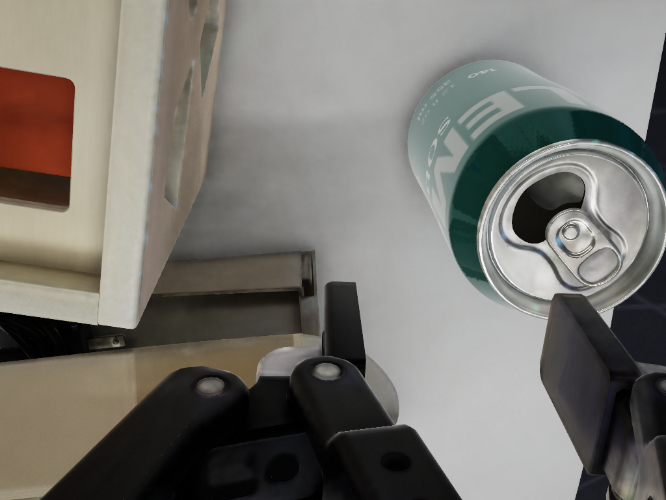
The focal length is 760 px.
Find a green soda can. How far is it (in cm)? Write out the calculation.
Pixel: (584, 174)
Edge pixels: (476, 289), (587, 99)
Span in the image = √((587 − 476)² + (289 − 99)²) = 220 px
Real span ≈ 6.4 cm
Depth = focal length × real span / span in the image = 760 × 6.4 / 220 = 22.1 cm
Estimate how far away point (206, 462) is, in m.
0.114
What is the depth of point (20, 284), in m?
0.190
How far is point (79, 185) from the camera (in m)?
0.193
